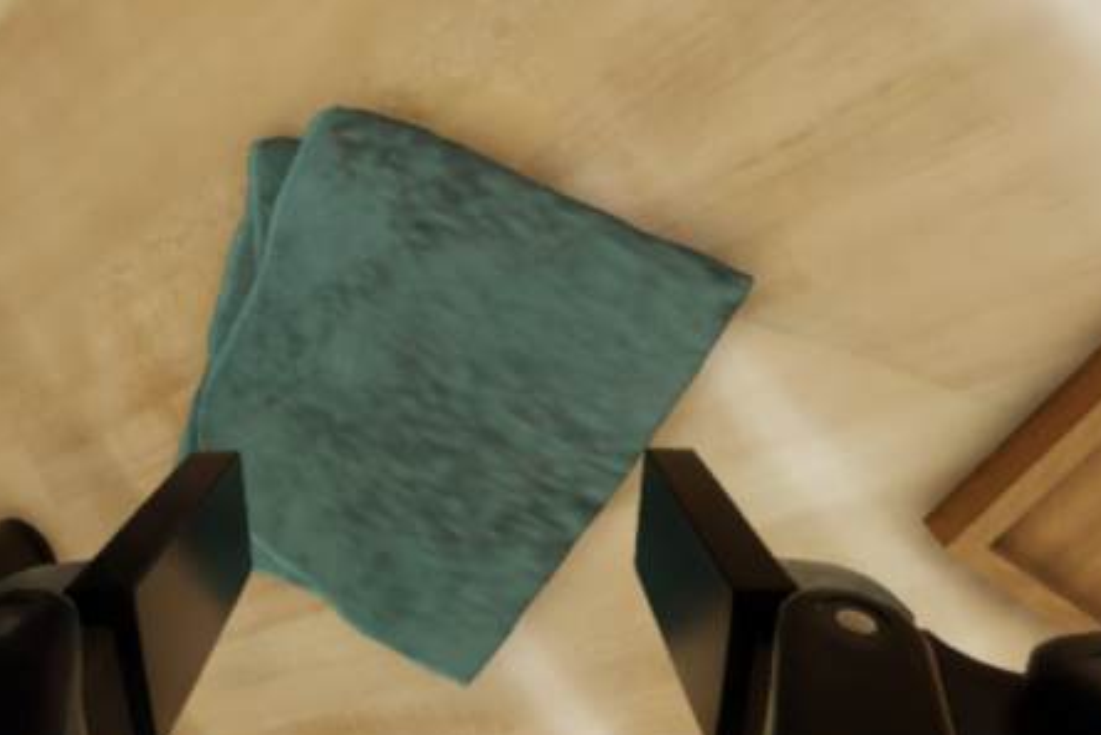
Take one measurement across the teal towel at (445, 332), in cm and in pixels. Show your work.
Actual span ≈ 20.0 cm
Edge pixels: (320, 596), (521, 173)
Span in pixels = sqrt((521 - 320)^2 + (596 - 173)^2) = 468 px
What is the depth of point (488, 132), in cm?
27.3
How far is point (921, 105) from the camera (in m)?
0.22
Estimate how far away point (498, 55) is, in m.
0.27
